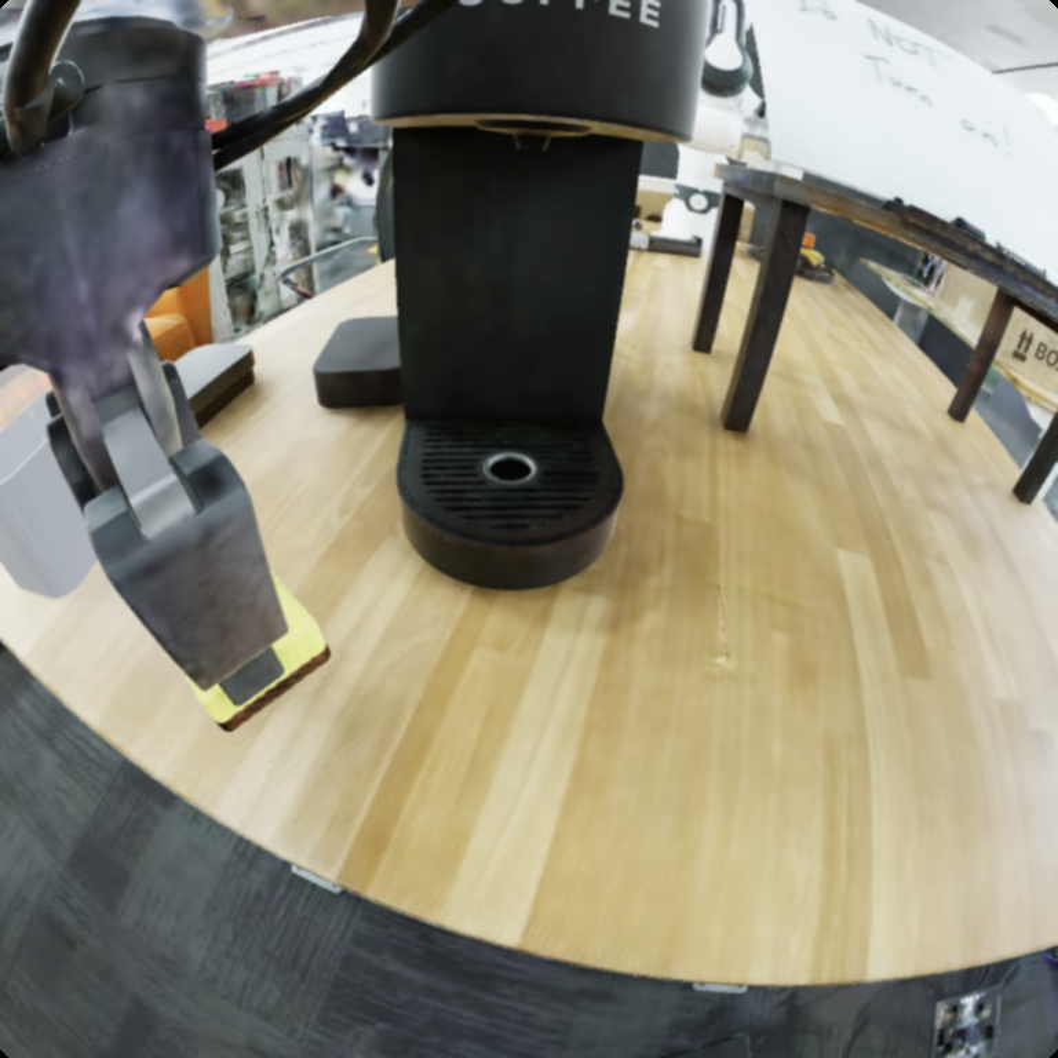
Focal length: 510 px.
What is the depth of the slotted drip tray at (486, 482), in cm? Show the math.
Real size ≈ 10.8 cm
Edge pixels: (403, 482), (615, 482)
Size in pixels = 615 - 403 = 212 px
Distance from the camera = focal length · real size / size in pixels = 510 · 10.8 / 212 = 26.0 cm
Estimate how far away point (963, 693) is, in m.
0.20
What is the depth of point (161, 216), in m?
0.06
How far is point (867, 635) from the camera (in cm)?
23.0
